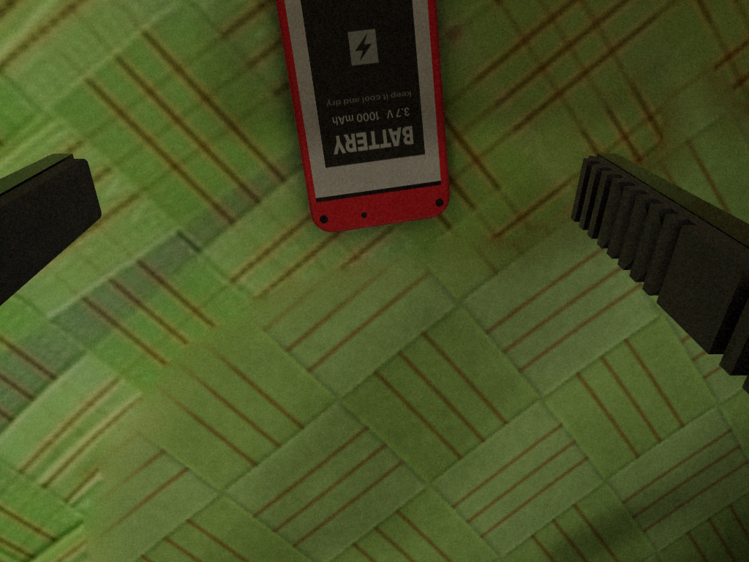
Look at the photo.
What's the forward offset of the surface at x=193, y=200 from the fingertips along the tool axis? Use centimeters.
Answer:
6.7 centimeters
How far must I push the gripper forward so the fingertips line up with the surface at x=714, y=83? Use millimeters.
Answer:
89 millimeters
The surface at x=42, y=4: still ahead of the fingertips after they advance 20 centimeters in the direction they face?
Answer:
no
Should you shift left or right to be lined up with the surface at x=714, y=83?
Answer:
right
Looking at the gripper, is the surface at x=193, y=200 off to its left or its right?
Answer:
left
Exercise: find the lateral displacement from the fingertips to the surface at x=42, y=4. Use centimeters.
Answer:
8.6 centimeters to the left
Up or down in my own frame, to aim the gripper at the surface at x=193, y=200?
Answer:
down
